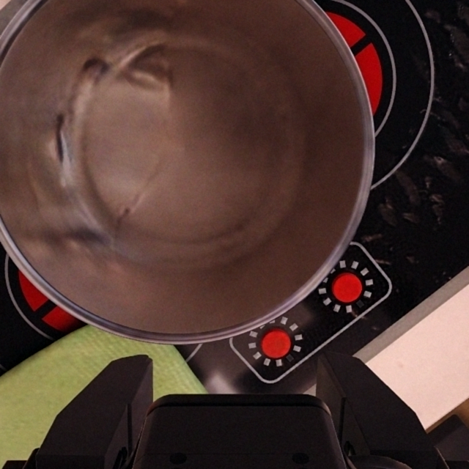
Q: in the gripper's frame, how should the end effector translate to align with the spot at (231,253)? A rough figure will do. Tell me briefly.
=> 0 centimeters left and 2 centimeters up in the gripper's frame.
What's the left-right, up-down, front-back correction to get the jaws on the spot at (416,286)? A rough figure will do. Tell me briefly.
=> Looks like 7 centimeters right, 1 centimeter up and 7 centimeters forward.
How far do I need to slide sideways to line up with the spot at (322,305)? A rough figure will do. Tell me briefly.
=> It's 4 centimeters right.
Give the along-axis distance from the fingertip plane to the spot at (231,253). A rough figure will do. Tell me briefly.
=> 6 centimeters forward.
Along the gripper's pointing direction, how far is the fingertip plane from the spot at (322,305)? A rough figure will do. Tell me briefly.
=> I'd say 7 centimeters.
